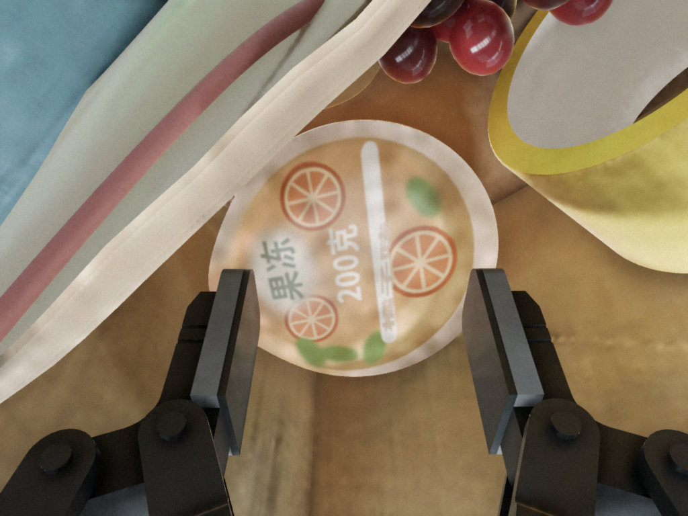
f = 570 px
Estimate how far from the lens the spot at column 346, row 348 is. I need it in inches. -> About 7.8 inches
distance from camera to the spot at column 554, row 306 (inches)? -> About 7.3 inches
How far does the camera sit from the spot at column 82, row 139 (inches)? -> About 5.2 inches
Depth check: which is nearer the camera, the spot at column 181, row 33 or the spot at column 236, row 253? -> The spot at column 181, row 33
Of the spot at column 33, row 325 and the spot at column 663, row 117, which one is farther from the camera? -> The spot at column 663, row 117
